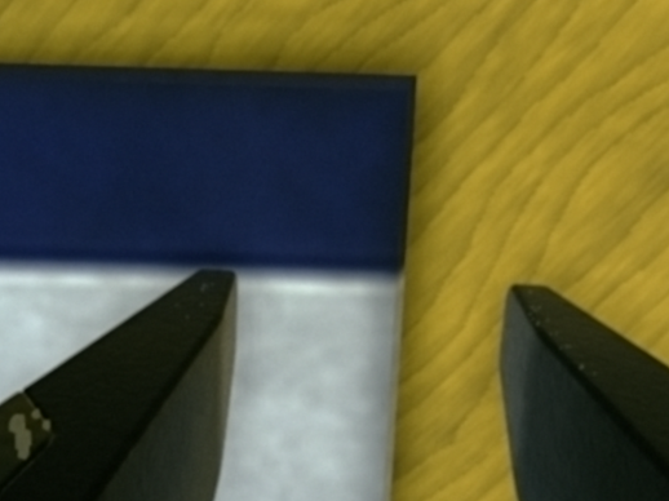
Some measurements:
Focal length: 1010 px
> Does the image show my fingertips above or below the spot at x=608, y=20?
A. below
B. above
A
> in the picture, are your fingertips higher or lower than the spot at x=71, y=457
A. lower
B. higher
B
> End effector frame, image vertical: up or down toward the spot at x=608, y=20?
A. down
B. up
B
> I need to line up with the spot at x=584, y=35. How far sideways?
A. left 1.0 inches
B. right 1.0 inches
B
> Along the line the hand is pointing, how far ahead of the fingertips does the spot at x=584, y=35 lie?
0.7 inches
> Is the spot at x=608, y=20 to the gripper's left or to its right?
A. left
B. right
B
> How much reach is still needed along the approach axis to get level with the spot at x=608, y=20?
0.7 inches
